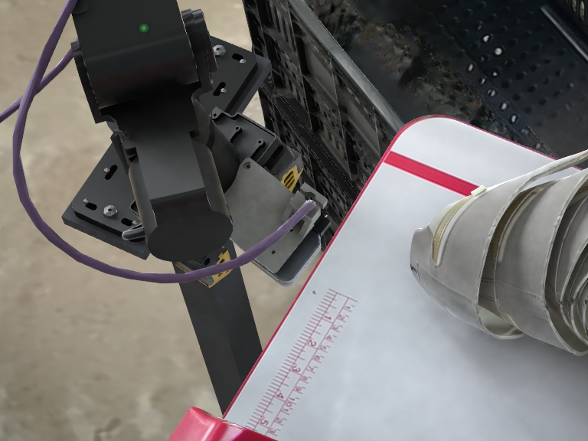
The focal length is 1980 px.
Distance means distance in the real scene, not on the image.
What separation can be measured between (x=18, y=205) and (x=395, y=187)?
42.13 inches

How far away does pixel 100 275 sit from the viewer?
253.0 cm

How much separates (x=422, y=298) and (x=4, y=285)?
1078 mm

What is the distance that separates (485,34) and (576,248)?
0.888 meters

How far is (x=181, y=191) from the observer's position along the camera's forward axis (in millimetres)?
1240

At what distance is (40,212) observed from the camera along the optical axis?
2588 millimetres

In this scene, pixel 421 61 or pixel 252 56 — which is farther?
pixel 421 61

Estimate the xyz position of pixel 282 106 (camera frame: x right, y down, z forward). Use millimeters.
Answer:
(-13, -131, 2282)

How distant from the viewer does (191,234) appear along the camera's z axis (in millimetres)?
1271

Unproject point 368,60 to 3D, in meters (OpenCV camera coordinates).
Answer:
(0.086, -0.184, 2.281)

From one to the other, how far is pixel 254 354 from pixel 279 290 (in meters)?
0.500

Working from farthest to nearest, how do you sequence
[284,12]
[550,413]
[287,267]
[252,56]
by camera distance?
[284,12], [252,56], [550,413], [287,267]

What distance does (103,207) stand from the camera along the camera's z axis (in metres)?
1.614

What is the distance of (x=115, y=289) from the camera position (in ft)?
8.257

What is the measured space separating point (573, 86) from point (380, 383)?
0.791 m

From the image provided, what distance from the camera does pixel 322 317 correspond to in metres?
1.570

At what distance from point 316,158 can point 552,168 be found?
0.801 m

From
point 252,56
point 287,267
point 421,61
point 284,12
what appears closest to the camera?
point 287,267

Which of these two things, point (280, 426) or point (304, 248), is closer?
point (304, 248)

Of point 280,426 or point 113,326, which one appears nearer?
point 280,426

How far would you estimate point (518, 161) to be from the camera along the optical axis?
5.328 feet

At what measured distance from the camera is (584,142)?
7.199 ft

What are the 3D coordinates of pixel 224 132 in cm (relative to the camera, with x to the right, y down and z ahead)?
(-4.9, -6.3, 140.5)
